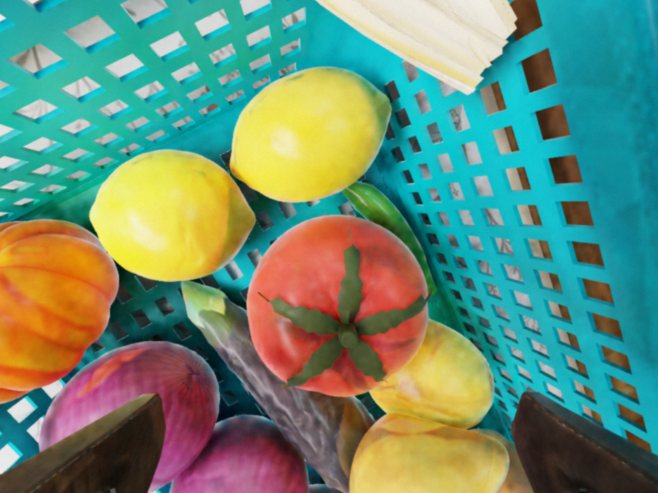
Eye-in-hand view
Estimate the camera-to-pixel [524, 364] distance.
148 millimetres
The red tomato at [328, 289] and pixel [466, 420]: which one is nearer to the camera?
the red tomato at [328, 289]
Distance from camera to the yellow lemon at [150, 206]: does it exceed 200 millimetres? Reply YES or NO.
NO
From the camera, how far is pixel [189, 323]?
165 millimetres
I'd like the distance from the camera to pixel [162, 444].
77 millimetres
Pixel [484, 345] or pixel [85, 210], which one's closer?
pixel [85, 210]
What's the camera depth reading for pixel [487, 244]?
126 millimetres
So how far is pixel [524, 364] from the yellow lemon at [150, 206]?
177 millimetres
